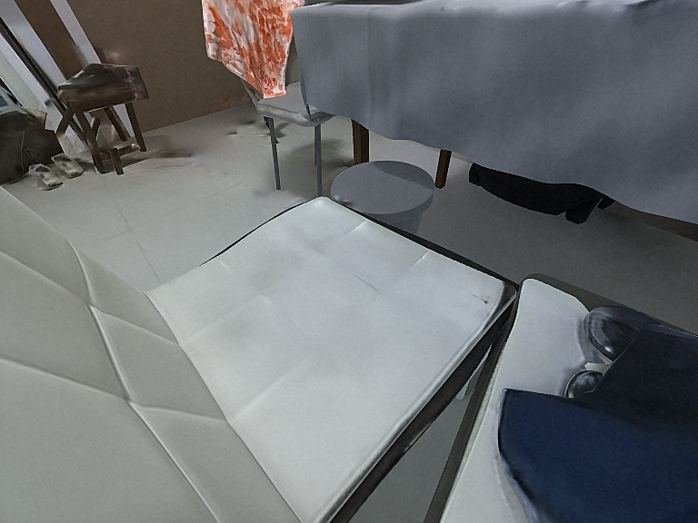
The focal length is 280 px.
Distance of pixel (599, 44) from the lens in cm? Return JSON. -> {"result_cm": 34.2}
Estimate the distance between the camera and pixel (536, 402). (in cm) Return JSON. -> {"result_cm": 29.2}
distance camera pixel (301, 334)
(in cm) Return JSON. -> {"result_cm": 39.1}
Of the two, pixel (419, 346) and pixel (52, 348), which is closest to the camera? Return JSON. -> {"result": "pixel (52, 348)"}
Is pixel (5, 302) located more distant from the camera compared to pixel (666, 176)? Return JSON. -> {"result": false}
In three-dimensional space, how far apart are pixel (599, 44) and pixel (666, 176) in cm? Return JSON. -> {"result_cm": 18.5}
